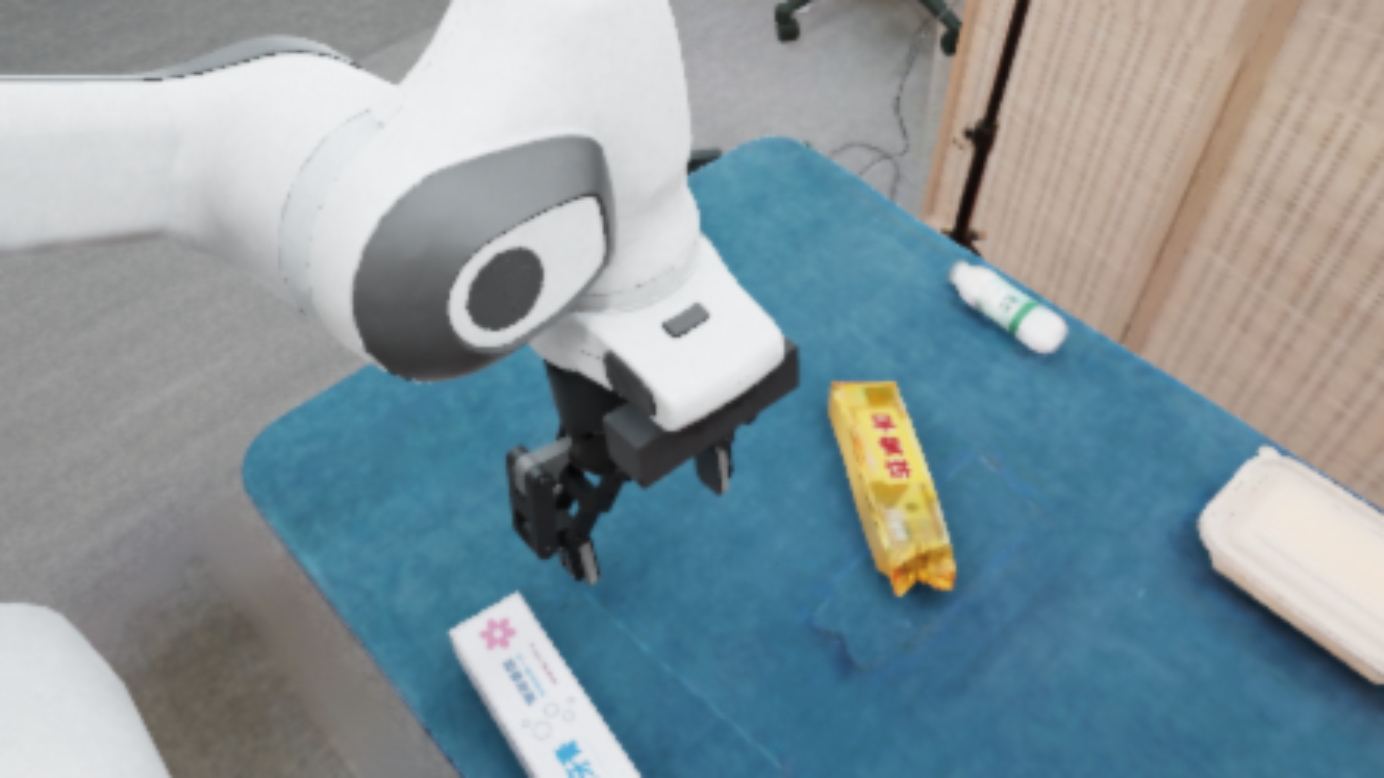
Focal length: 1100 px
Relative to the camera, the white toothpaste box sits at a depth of 75.5 cm.
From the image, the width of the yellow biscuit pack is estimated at 6.4 cm.
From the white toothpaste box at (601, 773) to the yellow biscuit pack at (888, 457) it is 35.0 cm.
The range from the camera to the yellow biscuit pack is 92.6 cm.
